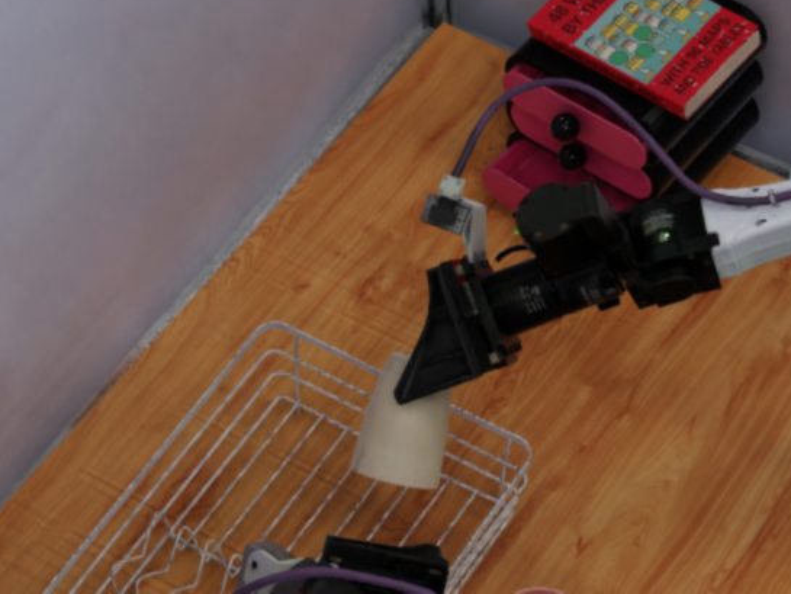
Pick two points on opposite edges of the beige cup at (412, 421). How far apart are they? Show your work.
Physical size ≈ 7.1 cm
Edge pixels: (367, 409), (446, 431)
Apparent size = √((446 − 367)² + (431 − 409)²) = 82 px
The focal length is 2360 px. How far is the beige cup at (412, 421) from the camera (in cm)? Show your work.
Depth = focal length × physical size ÷ apparent size = 2360 × 7.1 ÷ 82 = 204.3 cm
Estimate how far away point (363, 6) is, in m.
2.615
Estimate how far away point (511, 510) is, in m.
2.263
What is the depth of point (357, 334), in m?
2.437
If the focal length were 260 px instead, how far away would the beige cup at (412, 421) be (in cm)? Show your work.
Depth = focal length × physical size ÷ apparent size = 260 × 7.1 ÷ 82 = 22.5 cm
